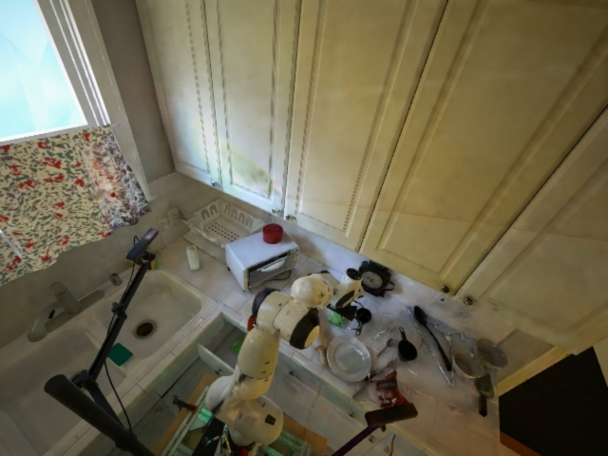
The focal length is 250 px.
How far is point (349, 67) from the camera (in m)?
0.740
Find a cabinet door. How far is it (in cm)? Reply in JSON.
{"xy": [262, 130], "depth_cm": 100.7}
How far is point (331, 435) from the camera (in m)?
1.474
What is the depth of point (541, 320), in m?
0.831
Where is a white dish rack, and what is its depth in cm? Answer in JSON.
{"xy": [195, 219], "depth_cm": 172.6}
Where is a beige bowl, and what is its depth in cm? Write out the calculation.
Location: (471, 366)
Opposite edges: (468, 350), (468, 377)
Span in the image = 377 - 350 = 27 px
Physical span ≈ 13.4 cm
Distance from the camera = focal length × physical span / span in the image = 250 × 13.4 / 27 = 124.1 cm
